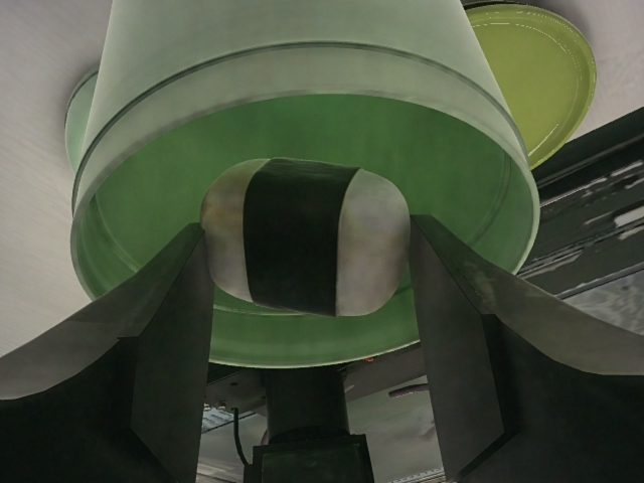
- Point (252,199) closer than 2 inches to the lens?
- no
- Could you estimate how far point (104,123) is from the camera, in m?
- That's 0.114 meters.
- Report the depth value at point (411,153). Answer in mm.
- It's 204 millimeters away.
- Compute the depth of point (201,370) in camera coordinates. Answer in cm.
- It's 13.1 centimeters away.
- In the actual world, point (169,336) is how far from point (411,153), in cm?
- 12.5 centimeters
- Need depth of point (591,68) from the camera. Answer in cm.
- I'd say 28.1 centimeters.
